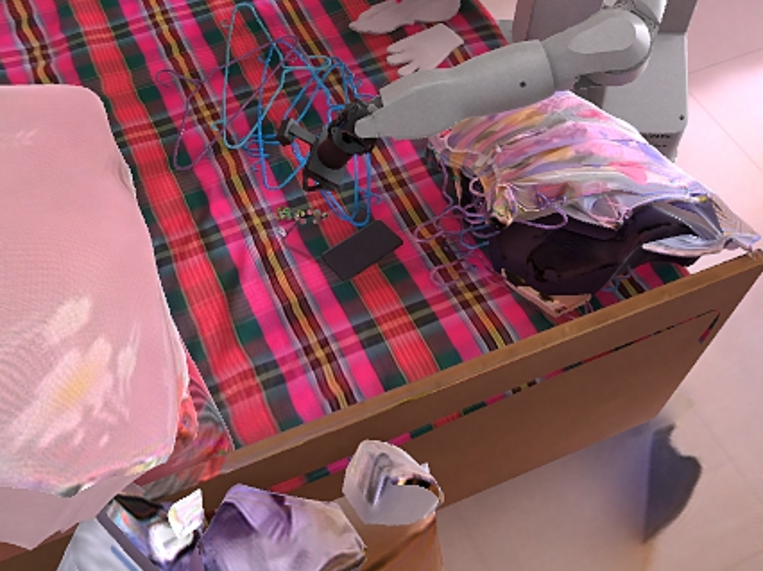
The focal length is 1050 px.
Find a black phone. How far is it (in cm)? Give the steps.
Pixel: (357, 251)
Edge pixels: (331, 269), (392, 230)
Span in pixels = sqrt((392 - 331)^2 + (269 - 230)^2) = 72 px
Real span: about 14.1 cm
Distance from the camera = focal length * real span / span in pixels = 1050 * 14.1 / 72 = 205.6 cm
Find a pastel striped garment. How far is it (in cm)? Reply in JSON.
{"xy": [615, 165], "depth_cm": 189.4}
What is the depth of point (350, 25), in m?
2.336
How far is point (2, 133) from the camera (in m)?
1.463
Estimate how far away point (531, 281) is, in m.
1.848
